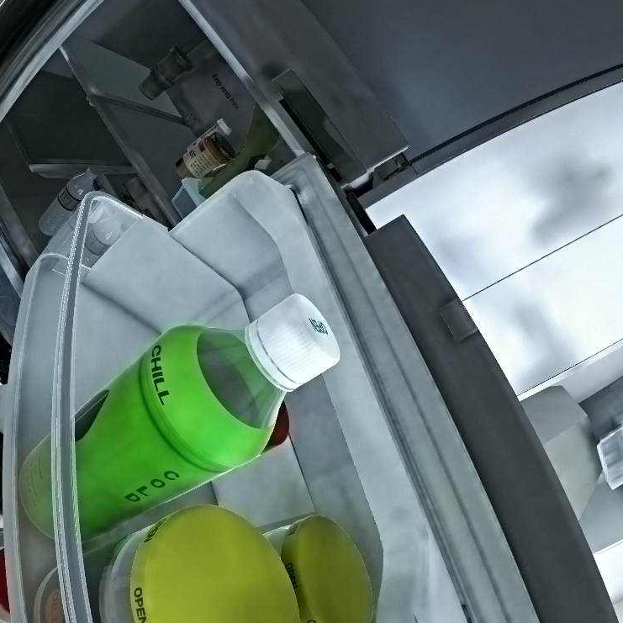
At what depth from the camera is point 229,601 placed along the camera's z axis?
12.3cm

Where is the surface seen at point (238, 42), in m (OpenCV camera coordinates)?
(-0.088, -0.309, 0.387)

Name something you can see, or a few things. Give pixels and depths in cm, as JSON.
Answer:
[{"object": "green bottle", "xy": [191, 377], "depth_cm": 13.6}]

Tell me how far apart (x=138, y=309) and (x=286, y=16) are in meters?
0.358

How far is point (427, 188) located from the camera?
0.808 metres

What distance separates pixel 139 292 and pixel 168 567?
29.6 cm

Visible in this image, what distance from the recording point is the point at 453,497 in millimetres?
168

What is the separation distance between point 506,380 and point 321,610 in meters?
0.155

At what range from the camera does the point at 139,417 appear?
0.451 ft

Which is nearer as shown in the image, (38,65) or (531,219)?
(38,65)

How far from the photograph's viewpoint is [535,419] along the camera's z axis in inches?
42.80

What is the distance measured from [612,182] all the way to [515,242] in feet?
0.957

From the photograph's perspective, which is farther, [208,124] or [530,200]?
[208,124]

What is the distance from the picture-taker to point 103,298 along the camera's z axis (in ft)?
1.160

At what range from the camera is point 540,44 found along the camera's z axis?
356mm

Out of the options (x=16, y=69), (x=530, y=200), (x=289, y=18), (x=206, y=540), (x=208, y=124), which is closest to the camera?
(x=206, y=540)

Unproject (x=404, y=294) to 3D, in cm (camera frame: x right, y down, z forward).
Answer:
(5.9, -1.1, 25.0)

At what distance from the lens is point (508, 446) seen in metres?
0.177
